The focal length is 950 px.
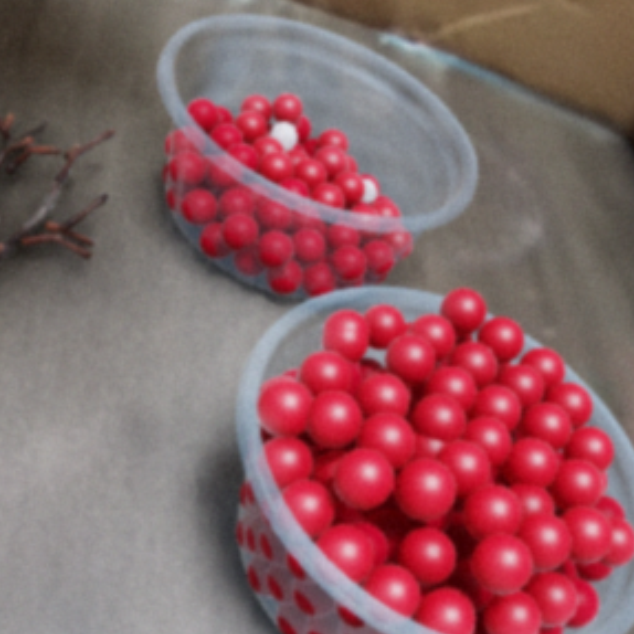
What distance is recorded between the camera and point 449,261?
1.323 feet

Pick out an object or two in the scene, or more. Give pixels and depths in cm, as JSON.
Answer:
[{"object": "bare stem", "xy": [56, 228], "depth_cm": 32.2}]

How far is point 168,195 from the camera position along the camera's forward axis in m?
0.350

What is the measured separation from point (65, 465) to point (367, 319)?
9.5 centimetres

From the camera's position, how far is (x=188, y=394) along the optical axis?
30.1 cm

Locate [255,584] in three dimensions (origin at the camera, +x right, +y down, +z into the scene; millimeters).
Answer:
(-16, 71, 250)

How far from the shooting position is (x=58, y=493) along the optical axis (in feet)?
0.854

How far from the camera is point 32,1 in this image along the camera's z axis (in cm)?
42.8

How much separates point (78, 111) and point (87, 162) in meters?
0.032

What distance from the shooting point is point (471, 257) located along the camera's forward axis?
1.351 feet

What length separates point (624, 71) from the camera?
0.531 metres

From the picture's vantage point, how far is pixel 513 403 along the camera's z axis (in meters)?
0.246

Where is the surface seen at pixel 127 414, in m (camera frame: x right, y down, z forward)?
(-0.057, 0.030, 0.287)
